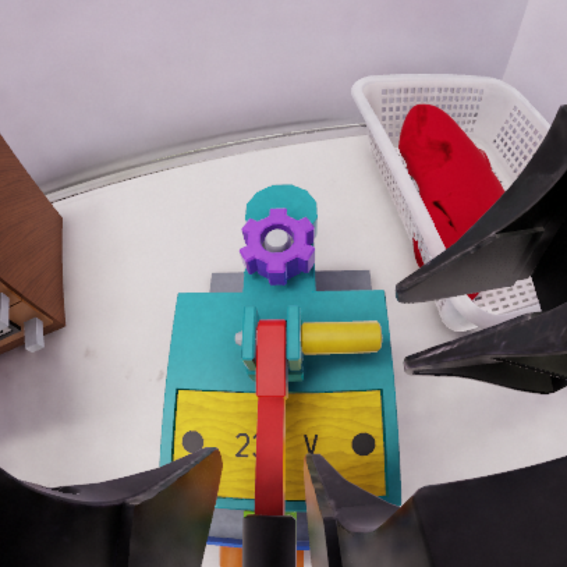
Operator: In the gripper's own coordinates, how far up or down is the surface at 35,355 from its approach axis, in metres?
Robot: The up/down move of the end effector in its own frame that lines it up with the surface at 35,355 is 0.128 m down.
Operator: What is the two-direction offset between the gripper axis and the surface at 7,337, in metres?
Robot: Aligning the claw with the surface at 7,337 in the end effector's frame takes 0.329 m left and 0.095 m down.
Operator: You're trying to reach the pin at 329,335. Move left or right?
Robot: My answer: right.
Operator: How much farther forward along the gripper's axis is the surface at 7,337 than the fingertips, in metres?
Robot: About 0.172 m along the axis.
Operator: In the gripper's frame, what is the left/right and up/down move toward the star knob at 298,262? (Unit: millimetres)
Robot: It's 13 mm right and 22 mm up in the gripper's frame.
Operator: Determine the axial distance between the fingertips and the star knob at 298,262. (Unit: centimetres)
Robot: 11.6 cm ahead.
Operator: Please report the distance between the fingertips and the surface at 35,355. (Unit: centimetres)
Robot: 37.9 cm in a straight line.
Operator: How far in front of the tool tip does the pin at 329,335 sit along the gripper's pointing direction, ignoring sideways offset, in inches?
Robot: Approx. 2.4 in.
